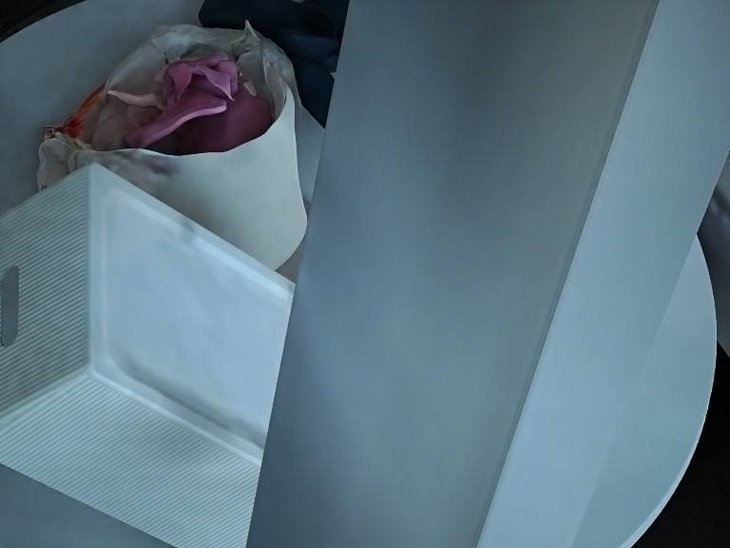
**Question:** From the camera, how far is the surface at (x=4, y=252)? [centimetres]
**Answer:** approx. 237cm

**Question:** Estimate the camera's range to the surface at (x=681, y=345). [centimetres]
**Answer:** approx. 278cm

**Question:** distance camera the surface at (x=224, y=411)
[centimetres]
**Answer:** approx. 234cm

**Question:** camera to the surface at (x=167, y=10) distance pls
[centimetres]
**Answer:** approx. 301cm

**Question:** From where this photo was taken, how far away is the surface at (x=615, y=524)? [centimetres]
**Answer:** approx. 261cm

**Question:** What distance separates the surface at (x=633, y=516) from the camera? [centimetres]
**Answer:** approx. 262cm

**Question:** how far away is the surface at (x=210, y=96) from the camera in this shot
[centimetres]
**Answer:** approx. 278cm

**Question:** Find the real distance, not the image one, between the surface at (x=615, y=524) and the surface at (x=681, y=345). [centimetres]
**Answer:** approx. 28cm

